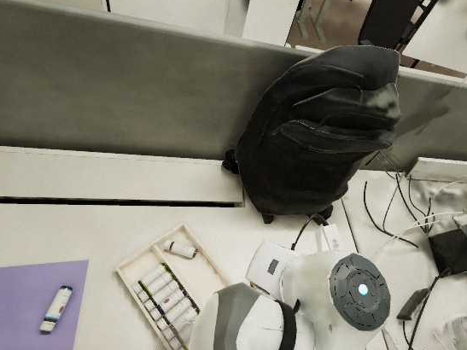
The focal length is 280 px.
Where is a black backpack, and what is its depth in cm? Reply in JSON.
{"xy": [305, 135], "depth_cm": 59.3}
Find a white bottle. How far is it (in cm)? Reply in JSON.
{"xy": [170, 303], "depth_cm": 60.5}
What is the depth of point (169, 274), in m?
0.64
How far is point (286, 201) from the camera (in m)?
0.78
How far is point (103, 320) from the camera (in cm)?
57.7
